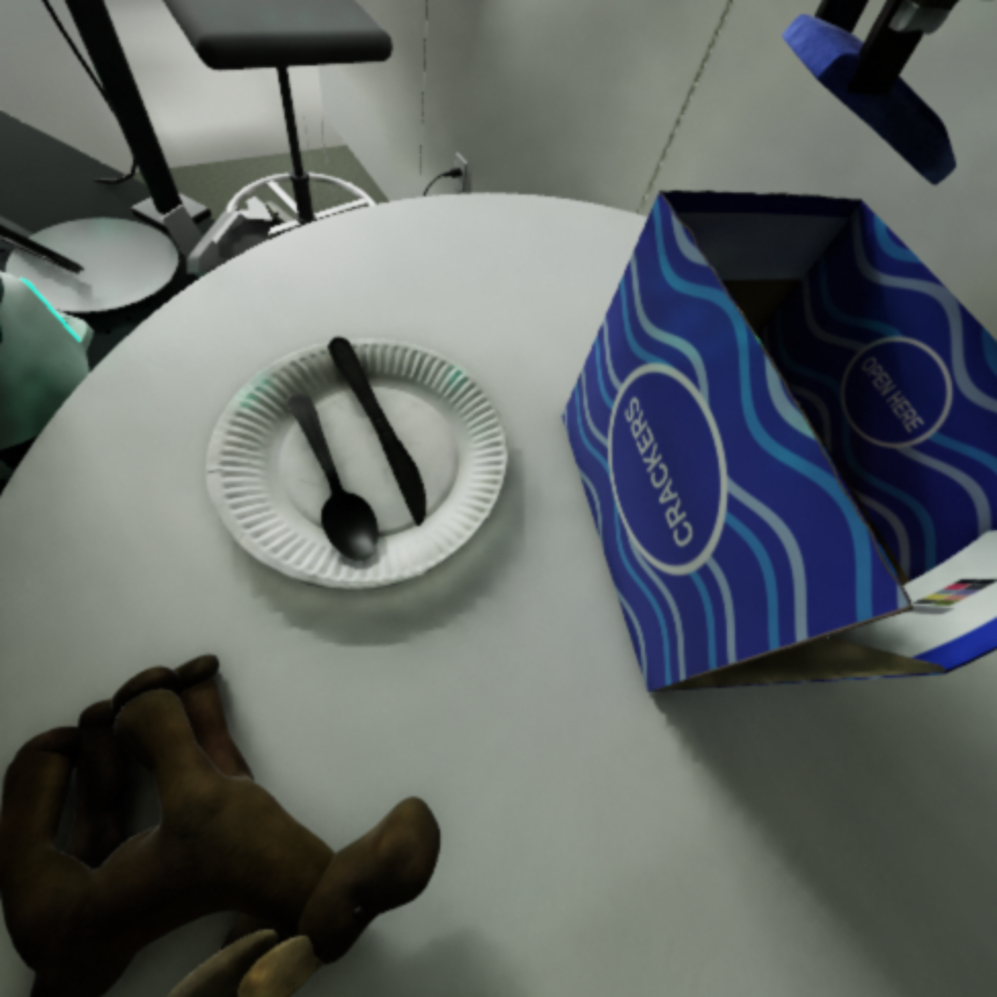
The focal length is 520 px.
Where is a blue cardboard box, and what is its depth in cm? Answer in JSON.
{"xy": [781, 422], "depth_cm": 23.5}
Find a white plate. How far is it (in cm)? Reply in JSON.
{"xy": [463, 430], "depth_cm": 45.1}
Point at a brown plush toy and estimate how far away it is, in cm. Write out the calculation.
Pixel: (154, 715)
Endpoints: (78, 718), (289, 996)
Size in the image = √((289 - 78)² + (996 - 718)²) = 349 px
True size ≈ 17.5 cm
Distance = focal length × true size / size in the image = 520 × 17.5 / 349 = 26.1 cm
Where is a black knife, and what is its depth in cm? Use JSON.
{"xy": [402, 461], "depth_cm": 42.2}
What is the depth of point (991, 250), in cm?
70.0
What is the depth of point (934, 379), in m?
0.317
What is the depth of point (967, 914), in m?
0.336
